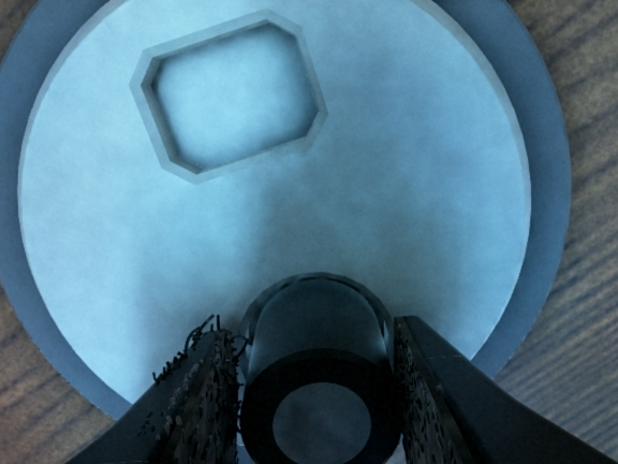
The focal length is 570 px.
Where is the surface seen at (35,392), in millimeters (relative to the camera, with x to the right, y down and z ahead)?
(-64, 38, 135)

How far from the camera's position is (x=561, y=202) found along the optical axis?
0.374 ft

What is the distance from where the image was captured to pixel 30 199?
0.10 meters

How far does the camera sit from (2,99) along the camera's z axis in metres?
0.11

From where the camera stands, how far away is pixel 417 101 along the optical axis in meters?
0.10

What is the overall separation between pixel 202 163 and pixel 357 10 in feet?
0.13

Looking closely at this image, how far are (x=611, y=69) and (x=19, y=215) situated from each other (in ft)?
0.40

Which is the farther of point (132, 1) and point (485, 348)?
point (485, 348)

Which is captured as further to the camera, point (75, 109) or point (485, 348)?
point (485, 348)

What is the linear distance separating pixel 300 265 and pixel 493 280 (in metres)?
0.04

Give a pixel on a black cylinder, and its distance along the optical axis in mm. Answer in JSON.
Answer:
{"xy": [324, 406], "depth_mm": 88}

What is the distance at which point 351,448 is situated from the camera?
0.295 feet

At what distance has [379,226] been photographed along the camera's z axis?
10.5 cm

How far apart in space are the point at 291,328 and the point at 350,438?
0.02 meters

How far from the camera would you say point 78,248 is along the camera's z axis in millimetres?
107

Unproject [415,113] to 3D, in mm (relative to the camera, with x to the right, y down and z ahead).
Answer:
(19, -21, 100)

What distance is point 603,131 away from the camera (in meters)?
0.12
